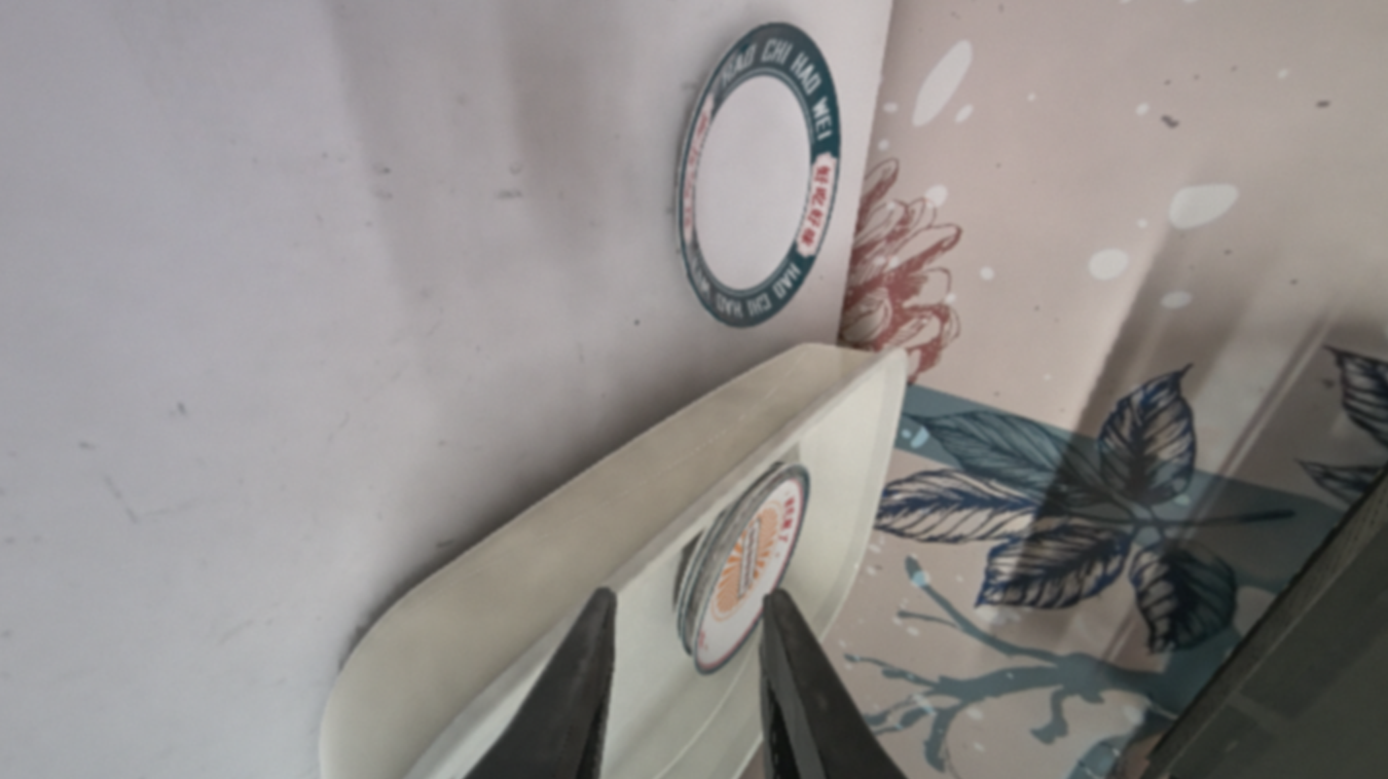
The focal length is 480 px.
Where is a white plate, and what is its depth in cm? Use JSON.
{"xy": [733, 580], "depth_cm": 40.9}
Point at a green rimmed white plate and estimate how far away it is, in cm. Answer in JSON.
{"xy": [780, 103], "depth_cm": 30.1}
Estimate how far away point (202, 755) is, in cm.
16.7
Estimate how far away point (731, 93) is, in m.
0.261
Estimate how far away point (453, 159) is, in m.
0.171
